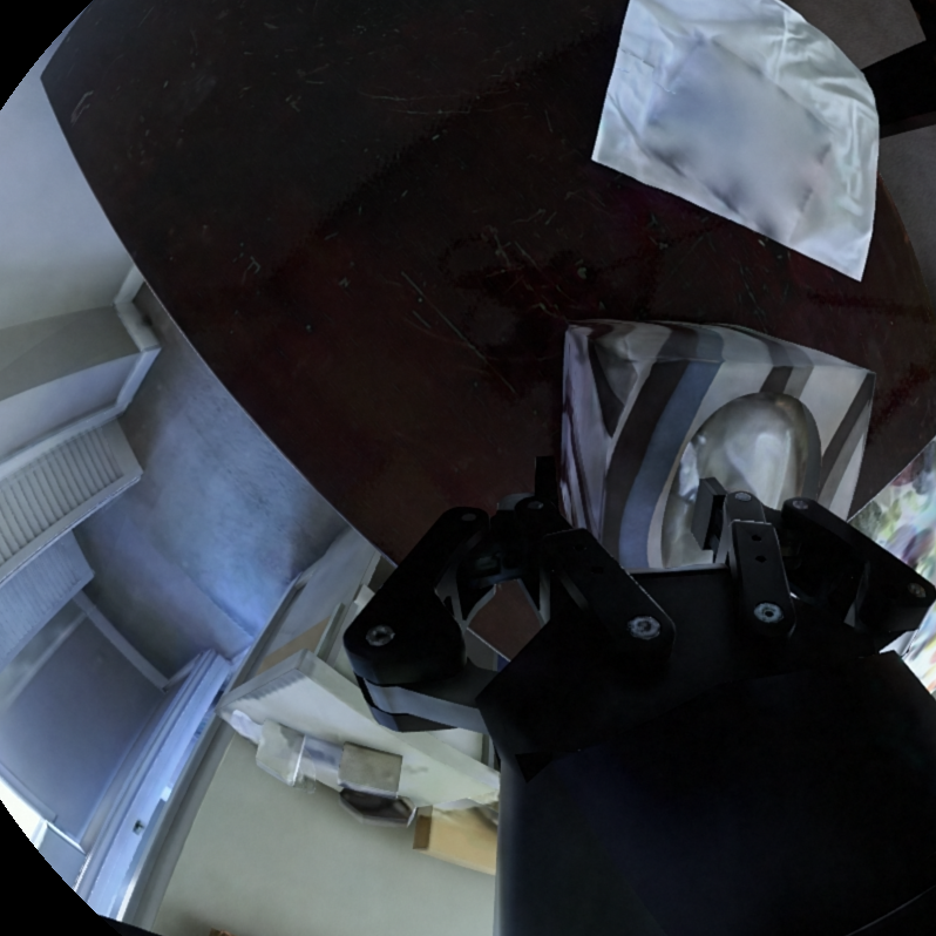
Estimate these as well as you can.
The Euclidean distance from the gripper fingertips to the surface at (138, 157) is sixteen inches.
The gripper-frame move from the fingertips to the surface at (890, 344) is ten inches to the right, two inches up and four inches forward.
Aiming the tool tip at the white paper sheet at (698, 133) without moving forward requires three inches to the right and seven inches up.
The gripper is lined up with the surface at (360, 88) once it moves five inches to the left and eight inches up.
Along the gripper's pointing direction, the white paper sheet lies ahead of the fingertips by four inches.
